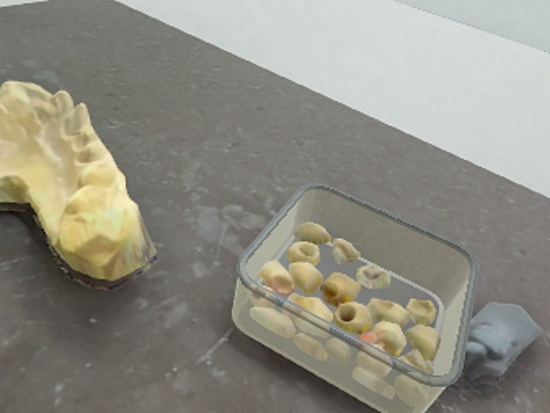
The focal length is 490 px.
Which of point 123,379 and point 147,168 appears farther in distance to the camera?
point 147,168

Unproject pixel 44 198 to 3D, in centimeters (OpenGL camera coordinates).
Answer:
(-5.9, 0.2, -12.0)

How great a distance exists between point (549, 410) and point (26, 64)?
224 millimetres

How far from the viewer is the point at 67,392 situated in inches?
3.87

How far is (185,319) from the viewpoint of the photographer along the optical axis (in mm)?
119

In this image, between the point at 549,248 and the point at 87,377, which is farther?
the point at 549,248

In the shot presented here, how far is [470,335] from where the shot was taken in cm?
12.8

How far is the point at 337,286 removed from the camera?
0.122 m

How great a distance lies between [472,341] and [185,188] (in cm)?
9.5

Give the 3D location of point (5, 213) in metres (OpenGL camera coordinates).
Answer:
(-0.077, -0.002, -0.134)

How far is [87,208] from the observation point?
105 millimetres

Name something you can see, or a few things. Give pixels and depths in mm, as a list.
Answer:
- yellow dental model (72, 172): 120 mm

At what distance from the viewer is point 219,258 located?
5.43 inches

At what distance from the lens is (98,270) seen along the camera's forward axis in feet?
0.374

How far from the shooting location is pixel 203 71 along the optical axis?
23.7cm

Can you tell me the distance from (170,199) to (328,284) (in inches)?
2.36

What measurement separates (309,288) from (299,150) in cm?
8.4

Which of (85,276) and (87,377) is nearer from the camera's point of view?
(87,377)
